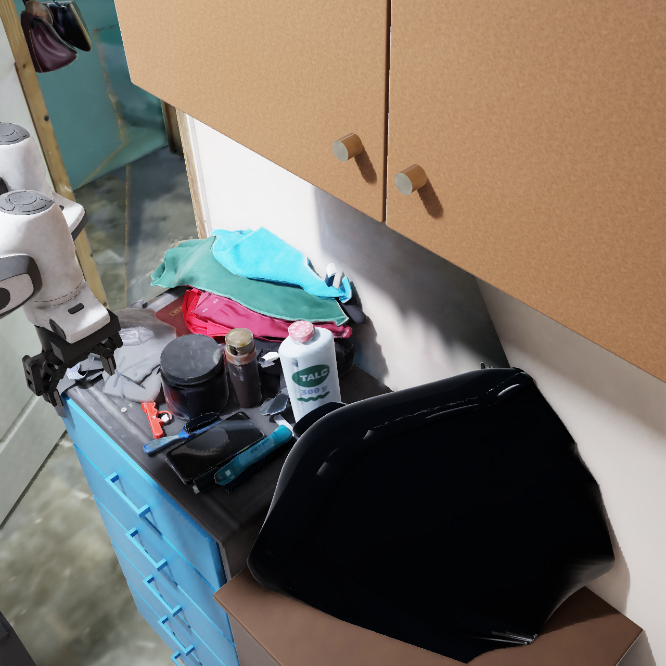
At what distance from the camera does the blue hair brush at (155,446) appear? ~151 cm.
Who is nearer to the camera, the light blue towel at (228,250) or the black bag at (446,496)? The black bag.
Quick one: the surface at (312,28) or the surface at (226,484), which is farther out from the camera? The surface at (226,484).
